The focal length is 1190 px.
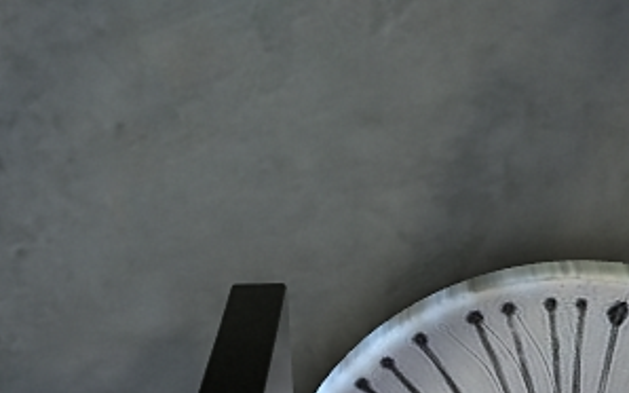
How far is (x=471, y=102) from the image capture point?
0.19 metres

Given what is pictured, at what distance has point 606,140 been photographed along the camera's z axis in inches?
7.35

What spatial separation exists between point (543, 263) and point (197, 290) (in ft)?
0.19

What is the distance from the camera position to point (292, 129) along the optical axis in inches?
7.46

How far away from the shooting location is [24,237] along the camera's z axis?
19.8cm

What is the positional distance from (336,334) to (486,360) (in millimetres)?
26

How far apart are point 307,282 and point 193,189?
0.079 feet

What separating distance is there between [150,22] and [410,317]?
61 millimetres

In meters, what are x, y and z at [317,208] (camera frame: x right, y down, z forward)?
(0.001, 0.002, 0.193)

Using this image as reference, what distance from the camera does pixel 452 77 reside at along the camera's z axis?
185 millimetres

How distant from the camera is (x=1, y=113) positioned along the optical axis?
192mm

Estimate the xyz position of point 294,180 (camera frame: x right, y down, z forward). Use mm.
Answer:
(-3, -2, 192)

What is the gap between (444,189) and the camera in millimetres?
191

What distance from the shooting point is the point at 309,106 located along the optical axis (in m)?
0.19

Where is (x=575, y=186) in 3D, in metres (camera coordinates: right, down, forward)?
(0.042, -0.002, 0.189)

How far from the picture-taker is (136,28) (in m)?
0.19
